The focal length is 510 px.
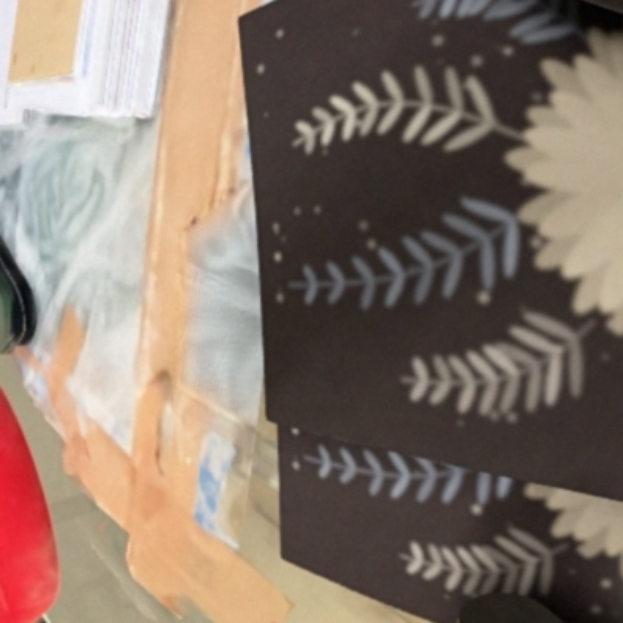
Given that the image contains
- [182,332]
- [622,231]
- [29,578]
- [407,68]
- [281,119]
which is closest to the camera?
[622,231]

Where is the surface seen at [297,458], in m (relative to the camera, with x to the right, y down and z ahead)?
(-0.003, 0.043, 0.146)

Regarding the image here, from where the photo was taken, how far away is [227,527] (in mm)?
254

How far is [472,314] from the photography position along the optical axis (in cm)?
10.5

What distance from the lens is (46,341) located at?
383 mm

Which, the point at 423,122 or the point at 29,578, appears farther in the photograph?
the point at 29,578

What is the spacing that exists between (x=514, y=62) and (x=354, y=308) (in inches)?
2.67

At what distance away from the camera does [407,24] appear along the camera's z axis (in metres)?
0.10

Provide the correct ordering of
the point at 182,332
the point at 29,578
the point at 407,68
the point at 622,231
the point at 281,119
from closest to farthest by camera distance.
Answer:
the point at 622,231 → the point at 407,68 → the point at 281,119 → the point at 182,332 → the point at 29,578

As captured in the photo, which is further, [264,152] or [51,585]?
[51,585]

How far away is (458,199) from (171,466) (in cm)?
24.0

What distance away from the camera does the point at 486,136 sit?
9.7 centimetres

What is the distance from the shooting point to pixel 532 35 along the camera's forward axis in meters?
0.09

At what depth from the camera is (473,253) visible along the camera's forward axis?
103mm

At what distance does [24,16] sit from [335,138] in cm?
29.1

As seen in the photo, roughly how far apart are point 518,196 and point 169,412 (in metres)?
0.23

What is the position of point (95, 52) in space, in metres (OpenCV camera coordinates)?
(-0.105, -0.138, 0.226)

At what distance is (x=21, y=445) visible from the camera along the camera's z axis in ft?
1.44

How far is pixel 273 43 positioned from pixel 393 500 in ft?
0.41

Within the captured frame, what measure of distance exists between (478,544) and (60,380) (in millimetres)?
359

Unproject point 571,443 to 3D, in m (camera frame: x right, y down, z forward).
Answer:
(0.054, 0.025, 0.092)

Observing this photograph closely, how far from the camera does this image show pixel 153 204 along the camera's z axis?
0.861 feet

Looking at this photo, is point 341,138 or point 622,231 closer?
point 622,231
